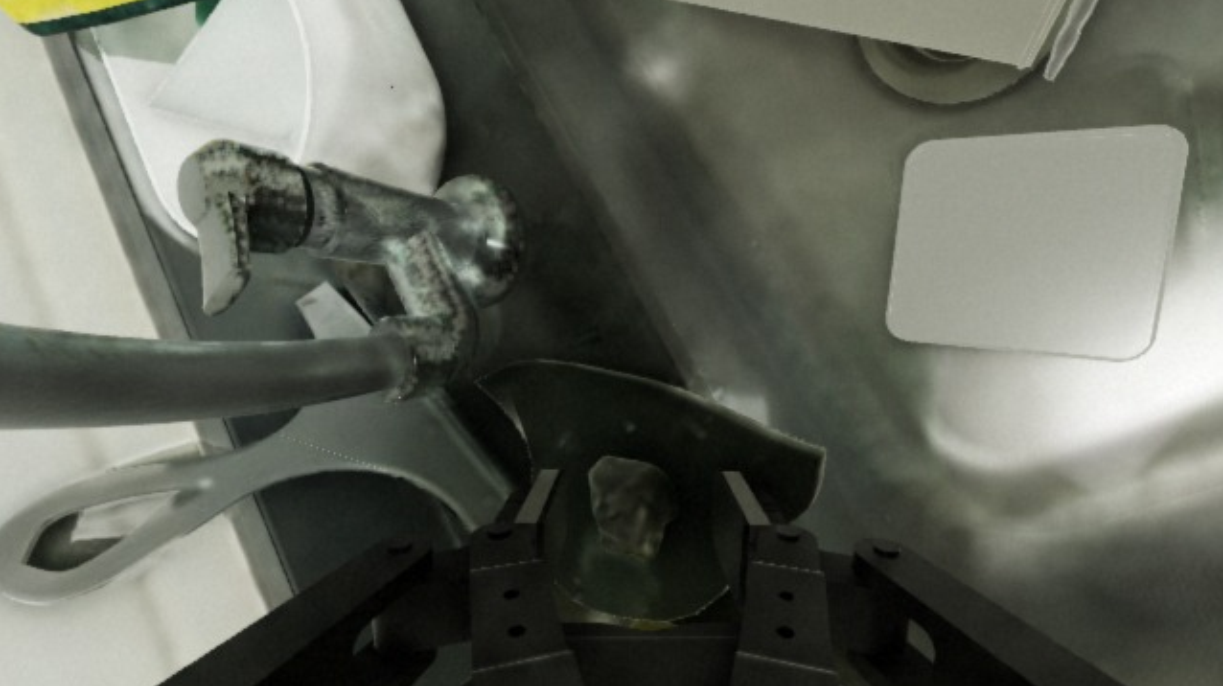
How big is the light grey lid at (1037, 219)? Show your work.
Physical size ≈ 10.0 cm
Opposite edges: (1024, 352), (1047, 132)
Size in pixels = √((1047 − 1024)² + (352 − 132)²) = 221 px
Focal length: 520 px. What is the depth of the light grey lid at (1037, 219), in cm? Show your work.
Distance from the camera = focal length × physical size ÷ size in pixels = 520 × 10.0 ÷ 221 = 23.5 cm
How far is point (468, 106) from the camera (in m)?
0.21
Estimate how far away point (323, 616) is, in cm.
8.3
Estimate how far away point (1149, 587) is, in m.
0.20
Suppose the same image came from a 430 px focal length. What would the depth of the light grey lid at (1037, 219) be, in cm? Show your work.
Distance from the camera = focal length × physical size ÷ size in pixels = 430 × 10.0 ÷ 221 = 19.5 cm
